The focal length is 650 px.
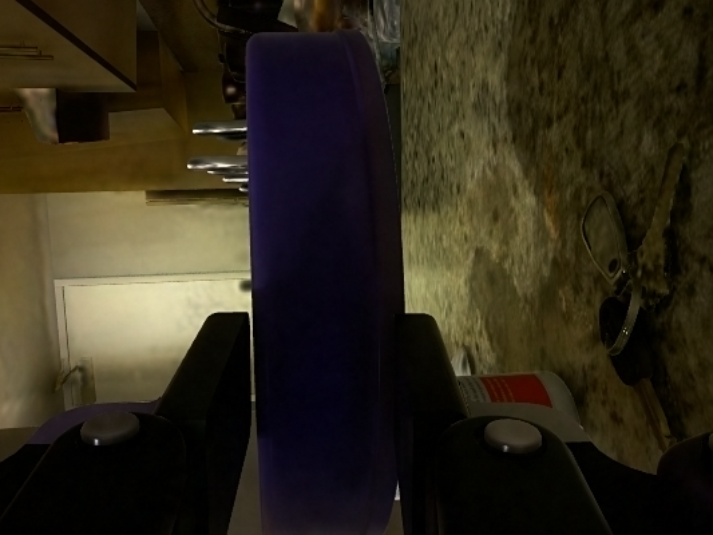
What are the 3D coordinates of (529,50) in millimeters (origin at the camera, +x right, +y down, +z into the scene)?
(82, -103, 309)

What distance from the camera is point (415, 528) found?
6.9 centimetres

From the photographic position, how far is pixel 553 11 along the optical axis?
11.18 inches

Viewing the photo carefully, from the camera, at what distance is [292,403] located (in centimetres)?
10.1

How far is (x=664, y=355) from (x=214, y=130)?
1.927 feet

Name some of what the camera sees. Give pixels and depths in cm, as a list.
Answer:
- small keys (595, 233): 25.0 cm
- knife (226, 163): 71.2 cm

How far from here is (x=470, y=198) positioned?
0.401m

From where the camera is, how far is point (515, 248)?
13.18 inches

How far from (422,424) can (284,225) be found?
0.044 m

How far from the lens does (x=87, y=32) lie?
1.362 metres

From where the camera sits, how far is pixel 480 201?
15.06 inches

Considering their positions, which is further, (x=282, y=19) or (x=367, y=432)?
(x=282, y=19)

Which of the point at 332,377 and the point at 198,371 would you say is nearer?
the point at 198,371

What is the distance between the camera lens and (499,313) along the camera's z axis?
1.183 feet

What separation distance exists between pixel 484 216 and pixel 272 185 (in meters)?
0.290

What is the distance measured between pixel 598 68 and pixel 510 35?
0.092m

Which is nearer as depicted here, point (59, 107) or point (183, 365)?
point (183, 365)

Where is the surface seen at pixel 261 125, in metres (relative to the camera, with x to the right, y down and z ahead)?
(-0.015, -0.023, 0.105)
